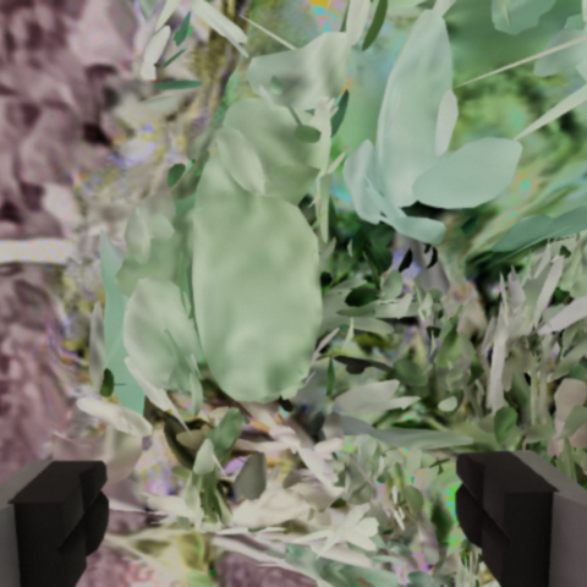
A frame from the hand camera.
Relative to the end effector, the point at [498, 358] falls on the right.
Straight-line range from the fingertips to the green leaf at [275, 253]: 9.5 centimetres.
Depth aside, aligning with the point at [333, 151] needs a move of 2.6 centimetres to the right and 9.9 centimetres up.
For the arm to point straight at the point at [283, 27], its up/down shift in the gripper's own frame is 16.6 centimetres up.
The remaining forward travel before the fingers are even with the point at [333, 151] is 10.3 centimetres.
